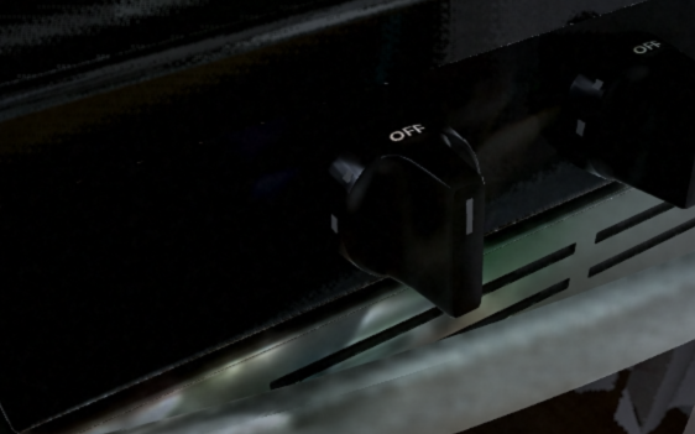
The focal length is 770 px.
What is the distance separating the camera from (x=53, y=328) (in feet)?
0.688

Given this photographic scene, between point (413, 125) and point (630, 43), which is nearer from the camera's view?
point (413, 125)

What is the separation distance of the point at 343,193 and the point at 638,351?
5.71 inches

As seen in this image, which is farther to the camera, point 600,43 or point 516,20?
point 600,43

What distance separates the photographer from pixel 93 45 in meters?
0.178

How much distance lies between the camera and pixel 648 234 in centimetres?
34.4

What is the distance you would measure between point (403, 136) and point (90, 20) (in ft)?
0.288

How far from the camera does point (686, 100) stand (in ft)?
0.788

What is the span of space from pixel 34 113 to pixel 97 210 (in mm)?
38

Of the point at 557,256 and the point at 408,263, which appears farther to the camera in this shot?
the point at 557,256

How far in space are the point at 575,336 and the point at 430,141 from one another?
0.326 feet

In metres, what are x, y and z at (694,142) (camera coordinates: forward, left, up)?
(0.244, -0.110, 0.024)

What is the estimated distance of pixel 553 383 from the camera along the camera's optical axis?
28.1 cm

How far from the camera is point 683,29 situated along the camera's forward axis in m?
0.274

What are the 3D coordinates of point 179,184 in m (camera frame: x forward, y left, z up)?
(0.206, 0.045, 0.009)

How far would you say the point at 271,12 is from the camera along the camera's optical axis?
187mm

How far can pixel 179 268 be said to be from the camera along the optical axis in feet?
0.722
